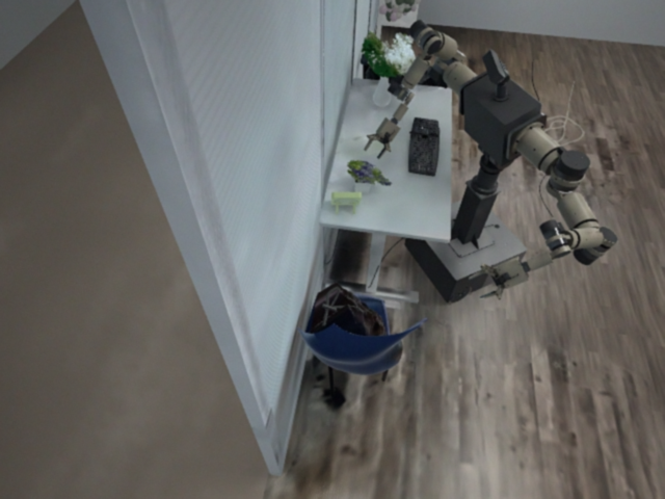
Input: Who's closer to the camera, the potted purple flowers at pixel (366, 177) or the blue chair at pixel (368, 352)?
1. the potted purple flowers 2. the blue chair
Output: 2. the blue chair
Input: Can you tell how far the white vase at pixel (380, 92) is from the camera?
1. 5.70 meters 2. 2.61 meters 3. 12.45 meters
Output: 2. 2.61 meters
Input: Between the light green desk fan at pixel (349, 195) and the black keyboard at pixel (428, 160), what's the distance?
1. 0.14 meters 2. 0.07 meters 3. 0.57 meters 4. 0.28 meters
Output: 3. 0.57 meters
Input: Need the farther of the white flower bouquet at pixel (386, 56) and the light green desk fan at pixel (349, 195) from the camera.
1. the white flower bouquet 2. the light green desk fan
Output: 1. the white flower bouquet
